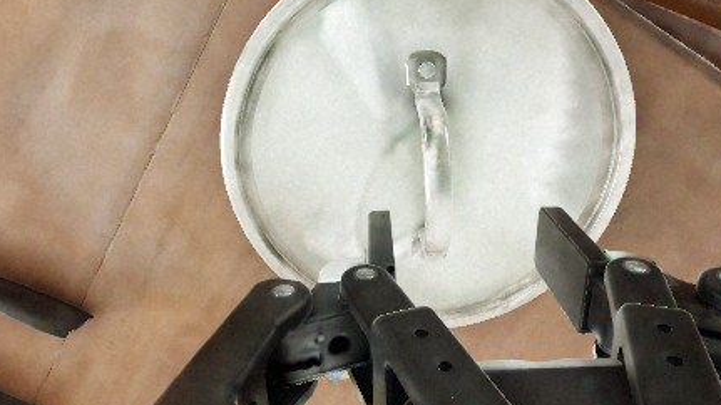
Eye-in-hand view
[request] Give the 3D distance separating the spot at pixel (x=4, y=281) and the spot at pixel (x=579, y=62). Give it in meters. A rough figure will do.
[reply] 0.33 m
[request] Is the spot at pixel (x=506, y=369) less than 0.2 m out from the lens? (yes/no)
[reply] yes
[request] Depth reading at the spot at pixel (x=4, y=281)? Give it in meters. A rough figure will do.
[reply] 0.31 m
